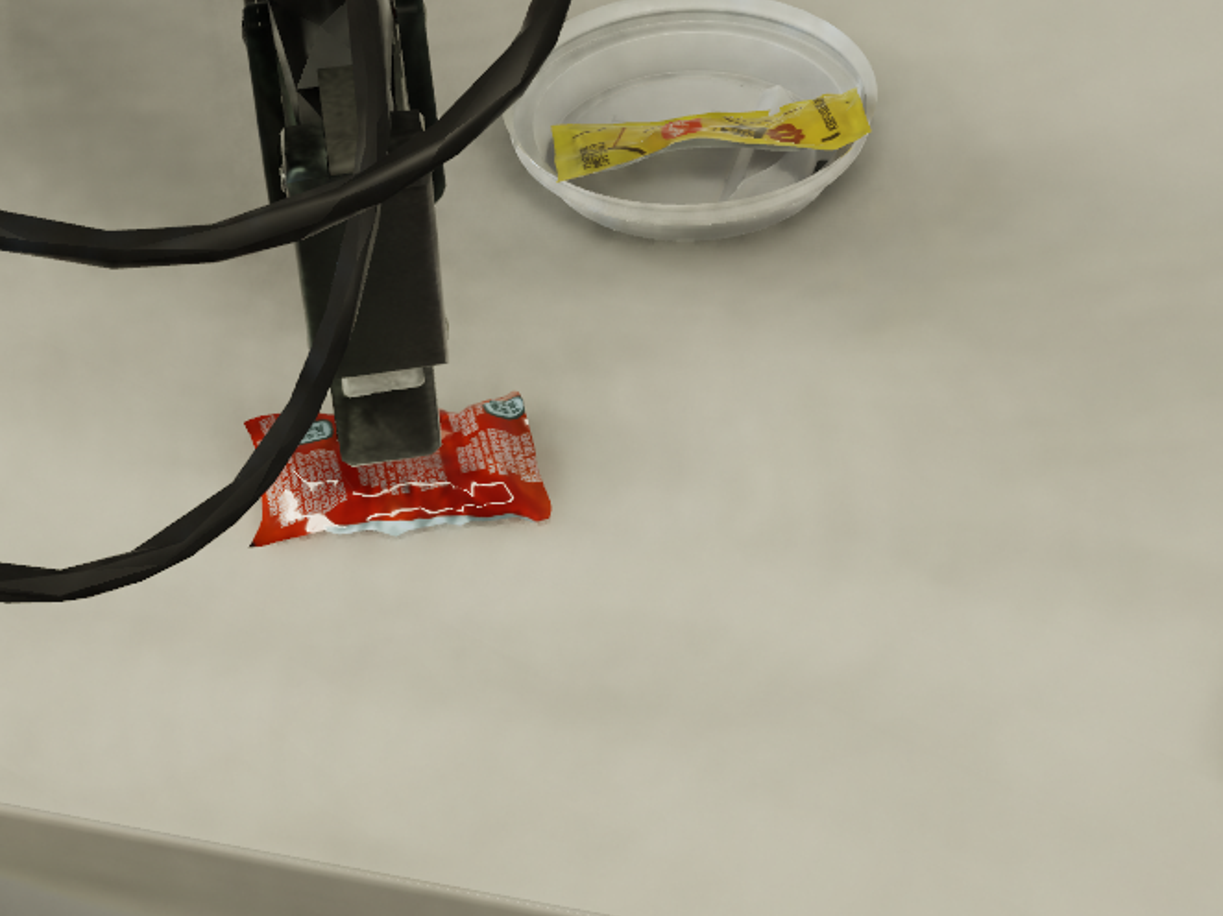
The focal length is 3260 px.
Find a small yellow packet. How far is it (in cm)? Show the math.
Position in the image: (813, 130)
Endpoints: (556, 154), (866, 115)
Size in pixels = √((866 - 556)² + (154 - 115)²) = 312 px
Real size ≈ 7.6 cm
Depth = focal length · real size / size in pixels = 3260 · 7.6 / 312 = 79.4 cm
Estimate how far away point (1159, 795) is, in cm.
65.0
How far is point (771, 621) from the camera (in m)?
0.693
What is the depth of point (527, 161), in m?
0.801
